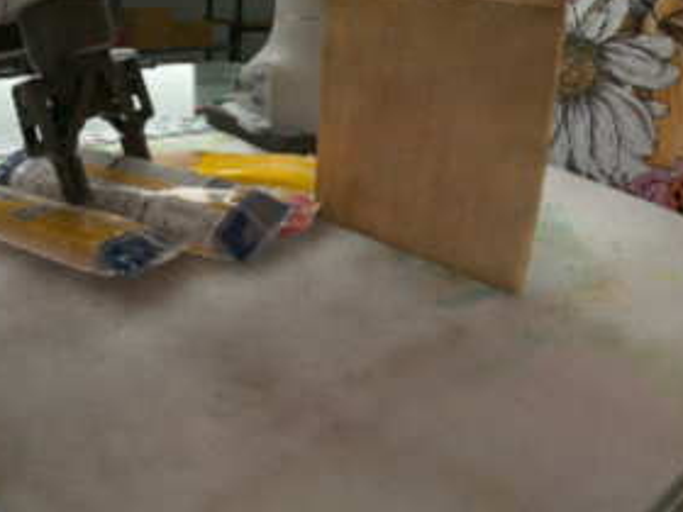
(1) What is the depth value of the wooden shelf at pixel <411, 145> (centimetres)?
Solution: 46.8 cm
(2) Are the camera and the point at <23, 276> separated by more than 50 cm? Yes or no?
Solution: no
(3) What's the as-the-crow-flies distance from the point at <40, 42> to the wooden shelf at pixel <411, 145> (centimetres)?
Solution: 29.5 cm
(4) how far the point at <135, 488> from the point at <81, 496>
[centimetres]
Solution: 2.3 cm
